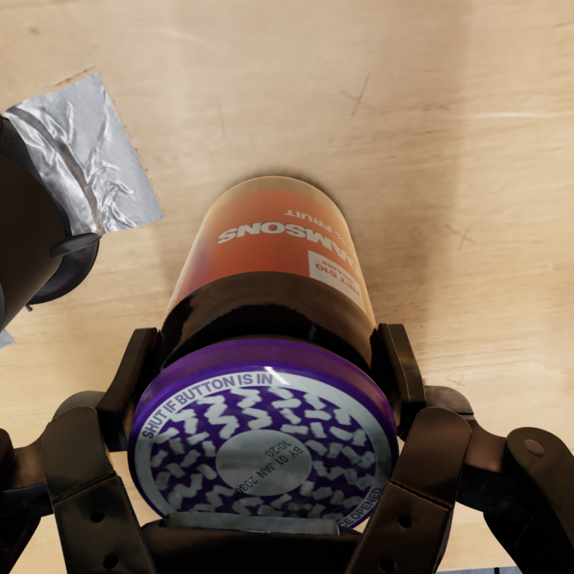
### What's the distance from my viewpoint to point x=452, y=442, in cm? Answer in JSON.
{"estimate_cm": 10.5}

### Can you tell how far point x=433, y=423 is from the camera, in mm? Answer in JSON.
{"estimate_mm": 110}

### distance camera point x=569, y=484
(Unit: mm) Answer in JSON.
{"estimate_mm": 95}

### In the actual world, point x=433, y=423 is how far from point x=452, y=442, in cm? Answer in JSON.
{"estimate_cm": 0.6}

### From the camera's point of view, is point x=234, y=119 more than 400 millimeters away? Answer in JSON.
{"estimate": false}

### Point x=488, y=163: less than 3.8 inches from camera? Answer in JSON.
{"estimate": false}

